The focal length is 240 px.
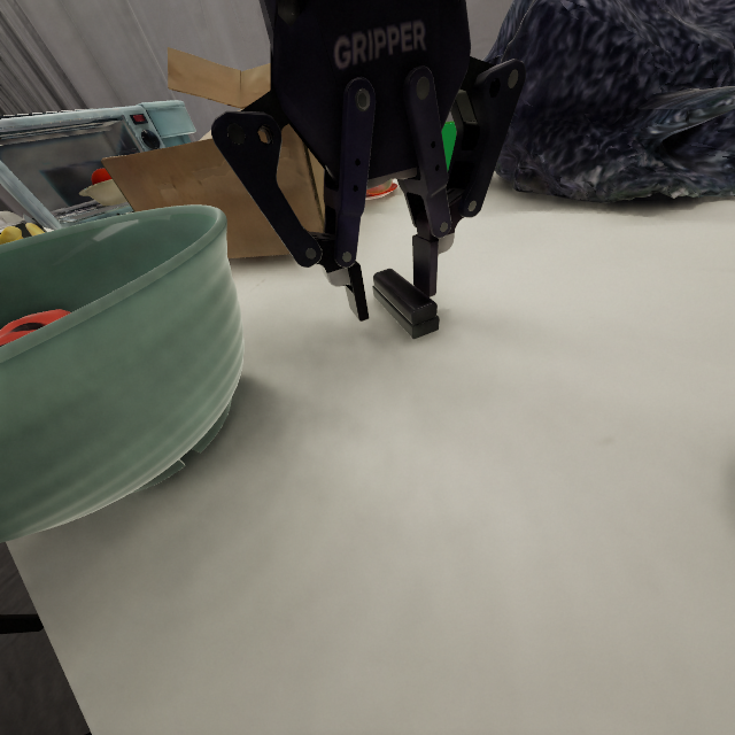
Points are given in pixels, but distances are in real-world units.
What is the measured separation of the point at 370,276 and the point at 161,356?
0.198 metres

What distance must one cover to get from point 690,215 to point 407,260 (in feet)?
0.864

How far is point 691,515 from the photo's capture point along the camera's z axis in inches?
3.21

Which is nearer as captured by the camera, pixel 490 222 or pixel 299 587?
pixel 299 587

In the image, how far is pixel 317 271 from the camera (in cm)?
26.3

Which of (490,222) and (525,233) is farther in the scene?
(490,222)

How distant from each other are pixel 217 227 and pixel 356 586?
0.425ft

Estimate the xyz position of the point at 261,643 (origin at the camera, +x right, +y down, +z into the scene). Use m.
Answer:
(-0.033, 0.085, 0.076)

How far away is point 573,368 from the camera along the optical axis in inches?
5.08

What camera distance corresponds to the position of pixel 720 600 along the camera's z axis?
68 millimetres

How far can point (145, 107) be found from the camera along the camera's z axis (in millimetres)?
592

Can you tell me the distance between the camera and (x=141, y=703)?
0.071 meters

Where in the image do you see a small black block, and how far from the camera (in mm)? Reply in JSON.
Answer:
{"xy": [392, 298], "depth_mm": 171}

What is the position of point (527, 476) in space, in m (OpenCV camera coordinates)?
(0.064, 0.043, 0.097)

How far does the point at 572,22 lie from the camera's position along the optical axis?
8.30 inches

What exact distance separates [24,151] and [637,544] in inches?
45.92

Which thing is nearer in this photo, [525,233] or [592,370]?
[592,370]

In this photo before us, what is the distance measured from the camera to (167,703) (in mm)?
70
